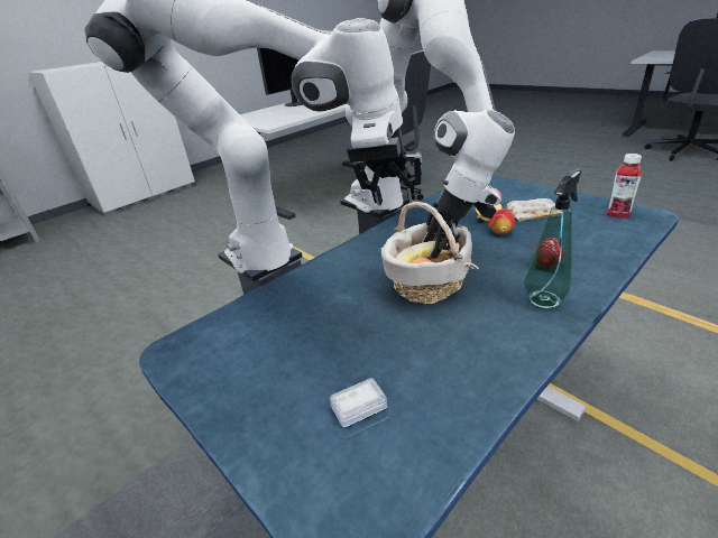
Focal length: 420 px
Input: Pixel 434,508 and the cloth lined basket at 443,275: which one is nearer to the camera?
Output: pixel 434,508
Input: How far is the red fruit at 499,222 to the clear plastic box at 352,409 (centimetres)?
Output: around 74.8 cm
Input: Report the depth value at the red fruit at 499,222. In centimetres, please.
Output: around 121.5 cm
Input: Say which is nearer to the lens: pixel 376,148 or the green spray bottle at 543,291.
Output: pixel 376,148
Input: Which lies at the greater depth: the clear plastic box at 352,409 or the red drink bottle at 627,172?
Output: the red drink bottle
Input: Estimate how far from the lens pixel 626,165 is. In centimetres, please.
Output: around 121.5 cm
